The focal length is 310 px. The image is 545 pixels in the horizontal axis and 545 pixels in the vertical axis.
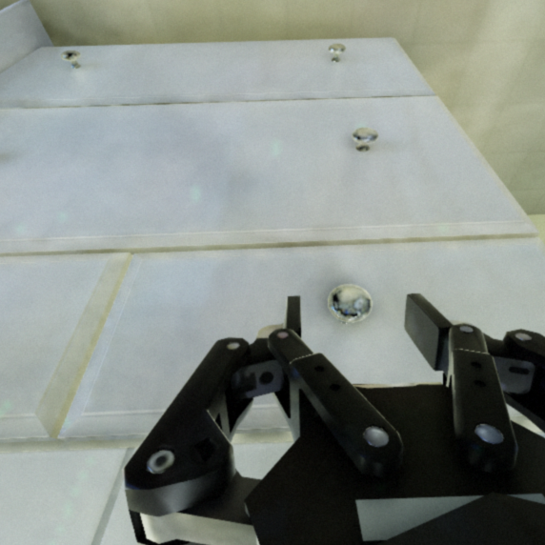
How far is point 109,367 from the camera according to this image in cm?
22.7

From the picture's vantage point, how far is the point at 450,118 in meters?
0.41

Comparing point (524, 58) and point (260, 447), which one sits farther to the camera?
point (524, 58)

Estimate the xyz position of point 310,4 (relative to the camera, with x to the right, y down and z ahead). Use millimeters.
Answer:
(88, -606, 686)

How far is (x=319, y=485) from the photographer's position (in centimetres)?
6.8

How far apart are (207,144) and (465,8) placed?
739 mm

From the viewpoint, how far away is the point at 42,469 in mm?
184

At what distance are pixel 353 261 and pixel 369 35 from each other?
742mm

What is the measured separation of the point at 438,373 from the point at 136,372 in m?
0.20

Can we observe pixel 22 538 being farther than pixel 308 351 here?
Yes

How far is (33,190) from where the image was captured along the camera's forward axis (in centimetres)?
36.3

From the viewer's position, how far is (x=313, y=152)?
0.37 meters

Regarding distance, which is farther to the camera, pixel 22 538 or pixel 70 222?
pixel 70 222

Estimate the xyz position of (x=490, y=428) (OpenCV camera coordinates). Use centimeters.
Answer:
(5.0, 3.6, 6.8)

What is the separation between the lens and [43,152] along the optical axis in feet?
1.35

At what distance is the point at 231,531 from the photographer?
7.0cm

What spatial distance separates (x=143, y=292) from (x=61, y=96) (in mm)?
449
